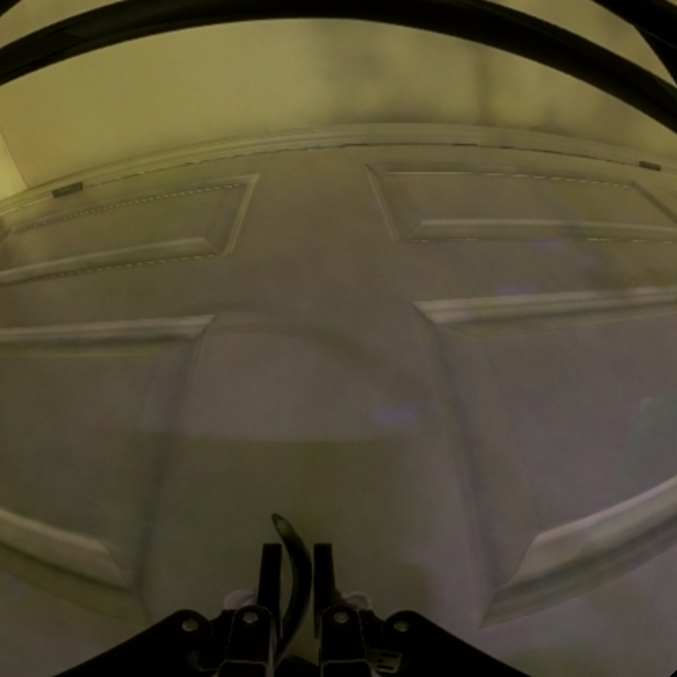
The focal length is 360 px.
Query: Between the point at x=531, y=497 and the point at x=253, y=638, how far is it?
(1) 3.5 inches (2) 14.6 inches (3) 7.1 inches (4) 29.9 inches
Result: 3
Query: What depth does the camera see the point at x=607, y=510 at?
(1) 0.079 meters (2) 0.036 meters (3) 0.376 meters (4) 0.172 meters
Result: 4
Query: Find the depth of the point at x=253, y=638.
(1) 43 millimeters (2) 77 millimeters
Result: 2
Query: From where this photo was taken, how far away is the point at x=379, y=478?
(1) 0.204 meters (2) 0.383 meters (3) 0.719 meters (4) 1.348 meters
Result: 1
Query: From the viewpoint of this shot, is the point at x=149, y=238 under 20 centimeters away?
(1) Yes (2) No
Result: 2
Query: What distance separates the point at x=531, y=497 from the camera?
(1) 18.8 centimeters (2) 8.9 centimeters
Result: 1
